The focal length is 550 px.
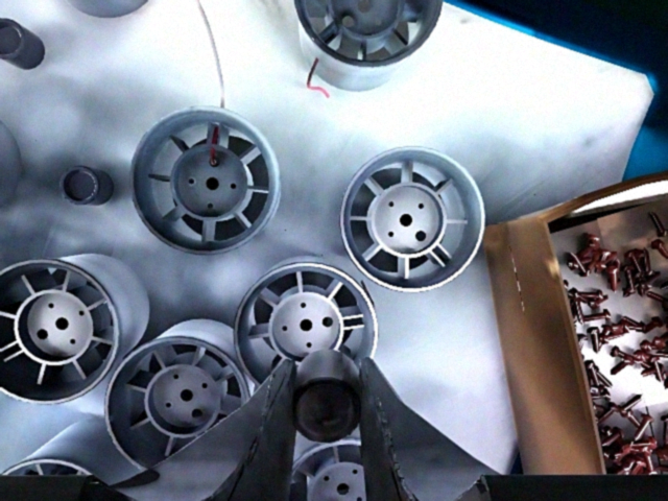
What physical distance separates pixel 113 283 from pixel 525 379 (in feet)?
0.600

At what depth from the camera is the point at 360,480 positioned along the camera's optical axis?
236 millimetres

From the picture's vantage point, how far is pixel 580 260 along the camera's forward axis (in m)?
0.226

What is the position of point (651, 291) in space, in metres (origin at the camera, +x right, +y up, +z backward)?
(0.131, -0.017, -0.227)

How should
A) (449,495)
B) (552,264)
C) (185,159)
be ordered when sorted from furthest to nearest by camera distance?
(185,159), (552,264), (449,495)

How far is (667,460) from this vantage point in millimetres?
227

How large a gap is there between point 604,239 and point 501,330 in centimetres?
6.3

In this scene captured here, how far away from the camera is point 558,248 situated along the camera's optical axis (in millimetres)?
231

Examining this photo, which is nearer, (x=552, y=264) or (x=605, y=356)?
(x=552, y=264)

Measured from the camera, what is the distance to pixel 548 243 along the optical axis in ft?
0.650

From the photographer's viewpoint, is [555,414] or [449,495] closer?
[449,495]

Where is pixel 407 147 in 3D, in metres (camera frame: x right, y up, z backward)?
(0.028, 0.039, -0.212)

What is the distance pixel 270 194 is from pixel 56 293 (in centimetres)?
9.8

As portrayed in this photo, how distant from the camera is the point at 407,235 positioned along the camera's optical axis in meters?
0.230

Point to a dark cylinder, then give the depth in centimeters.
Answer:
(313, 401), 14.0 centimeters

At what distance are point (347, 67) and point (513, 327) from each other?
0.135 meters

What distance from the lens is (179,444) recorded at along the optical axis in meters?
0.238

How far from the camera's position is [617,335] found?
228 millimetres
